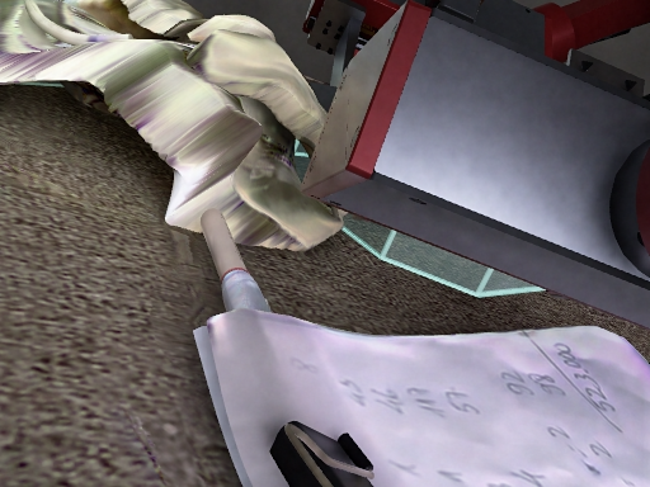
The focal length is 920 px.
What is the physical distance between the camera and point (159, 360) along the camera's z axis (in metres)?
0.26

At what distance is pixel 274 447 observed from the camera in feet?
0.71

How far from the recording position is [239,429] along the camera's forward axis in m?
0.22

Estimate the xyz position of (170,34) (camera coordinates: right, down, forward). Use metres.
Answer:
(-0.060, -0.082, 0.360)

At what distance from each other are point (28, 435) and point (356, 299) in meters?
0.16

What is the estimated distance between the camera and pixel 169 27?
0.38 m

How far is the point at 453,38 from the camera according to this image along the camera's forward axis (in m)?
0.21

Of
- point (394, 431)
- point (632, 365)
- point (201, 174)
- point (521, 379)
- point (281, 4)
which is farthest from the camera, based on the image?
point (281, 4)

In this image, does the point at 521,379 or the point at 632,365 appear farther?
the point at 632,365

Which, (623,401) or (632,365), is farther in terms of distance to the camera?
(632,365)

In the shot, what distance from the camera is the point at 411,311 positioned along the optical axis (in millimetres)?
363

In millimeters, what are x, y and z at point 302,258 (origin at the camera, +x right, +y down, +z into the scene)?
(-9, 6, 366)

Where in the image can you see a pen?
[218, 236]

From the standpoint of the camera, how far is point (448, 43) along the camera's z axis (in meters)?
0.21

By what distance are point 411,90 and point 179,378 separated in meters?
0.10

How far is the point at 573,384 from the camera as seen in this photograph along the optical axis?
1.073 ft

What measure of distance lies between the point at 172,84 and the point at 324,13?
253mm

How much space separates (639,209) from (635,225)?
0.01 metres
